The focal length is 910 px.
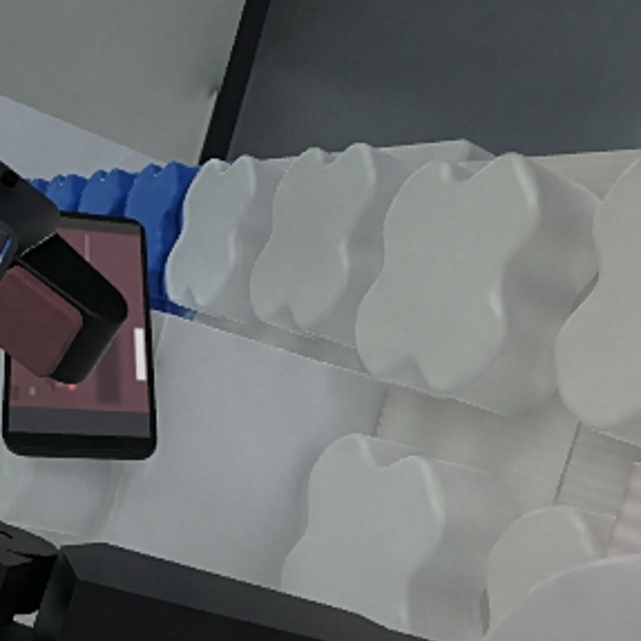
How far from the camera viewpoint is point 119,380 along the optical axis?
45.2 centimetres

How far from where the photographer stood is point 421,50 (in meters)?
2.045

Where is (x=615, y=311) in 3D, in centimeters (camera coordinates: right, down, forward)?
(11.7, -0.2, 36.6)

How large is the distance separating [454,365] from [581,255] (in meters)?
0.078

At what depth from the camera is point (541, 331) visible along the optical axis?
43.0 cm

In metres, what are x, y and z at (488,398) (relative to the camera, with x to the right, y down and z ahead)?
(0.081, 0.039, 0.442)

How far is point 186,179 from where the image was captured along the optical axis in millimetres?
817

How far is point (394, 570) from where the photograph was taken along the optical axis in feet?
1.402

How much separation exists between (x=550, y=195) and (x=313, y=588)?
0.762ft

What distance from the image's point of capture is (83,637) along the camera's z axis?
78 millimetres

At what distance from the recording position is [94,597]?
3.07 inches

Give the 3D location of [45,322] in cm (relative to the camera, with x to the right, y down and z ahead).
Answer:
(-6.4, 0.1, 21.2)

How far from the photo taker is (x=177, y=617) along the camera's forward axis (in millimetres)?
81

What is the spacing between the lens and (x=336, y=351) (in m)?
0.612
